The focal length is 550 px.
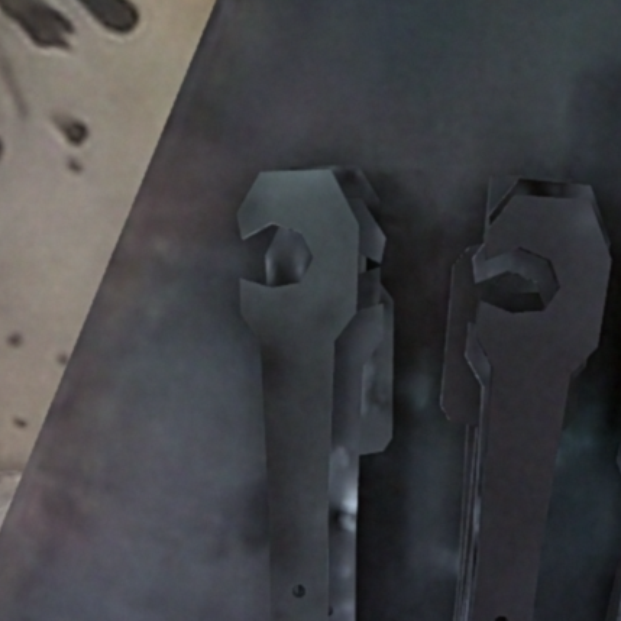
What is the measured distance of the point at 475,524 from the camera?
0.113 m

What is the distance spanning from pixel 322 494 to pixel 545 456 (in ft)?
0.149

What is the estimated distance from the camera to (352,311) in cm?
11.1

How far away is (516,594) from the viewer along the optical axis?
0.111m

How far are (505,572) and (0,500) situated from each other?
0.135 meters

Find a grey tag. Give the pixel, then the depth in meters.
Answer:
(294, 484), 0.112 meters

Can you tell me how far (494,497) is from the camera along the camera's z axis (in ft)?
0.364

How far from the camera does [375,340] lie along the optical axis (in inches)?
4.46

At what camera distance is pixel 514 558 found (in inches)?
4.35

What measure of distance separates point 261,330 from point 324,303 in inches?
0.55

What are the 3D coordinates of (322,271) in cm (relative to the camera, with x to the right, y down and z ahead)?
(0.2, -0.8, 11.1)

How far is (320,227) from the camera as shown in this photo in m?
0.111

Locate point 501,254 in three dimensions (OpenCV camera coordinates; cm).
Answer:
(3.7, -1.1, 11.1)

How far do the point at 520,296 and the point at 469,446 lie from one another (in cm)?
3.4

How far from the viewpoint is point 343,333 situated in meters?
0.114
